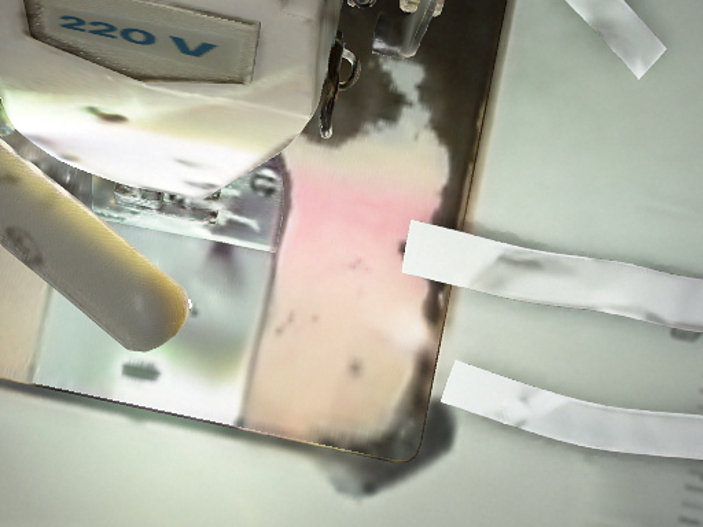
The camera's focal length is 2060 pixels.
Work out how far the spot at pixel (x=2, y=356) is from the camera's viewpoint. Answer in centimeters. It's about 61.2 centimeters away.
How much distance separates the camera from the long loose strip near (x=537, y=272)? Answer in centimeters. About 62.5 centimeters from the camera.
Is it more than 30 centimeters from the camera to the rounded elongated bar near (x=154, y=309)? Yes
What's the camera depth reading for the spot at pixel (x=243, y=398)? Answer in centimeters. Around 61.5 centimeters.
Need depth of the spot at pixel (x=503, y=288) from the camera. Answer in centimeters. 62.4 centimeters, roughly.
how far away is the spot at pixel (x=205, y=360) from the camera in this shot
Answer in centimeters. Roughly 61.7 centimeters from the viewpoint.
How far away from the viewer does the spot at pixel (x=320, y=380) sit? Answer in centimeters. The spot at pixel (x=320, y=380) sits about 61.9 centimeters away.
